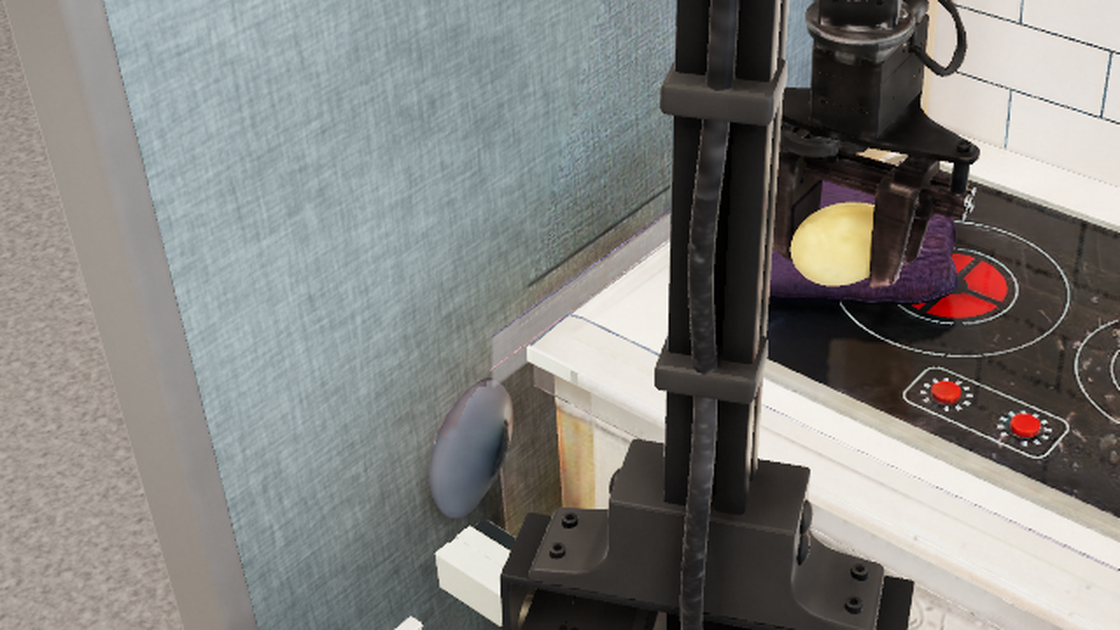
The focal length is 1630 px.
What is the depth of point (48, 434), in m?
1.716
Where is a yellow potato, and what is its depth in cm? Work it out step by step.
Pixel: (826, 245)
Endpoints: (833, 205), (833, 285)
Span in pixels = 285 - 205 = 80 px
True span ≈ 3.4 cm
Depth = focal length × true span / span in pixels = 1630 × 3.4 / 80 = 69.3 cm
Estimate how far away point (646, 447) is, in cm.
41.2
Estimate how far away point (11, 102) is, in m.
2.304
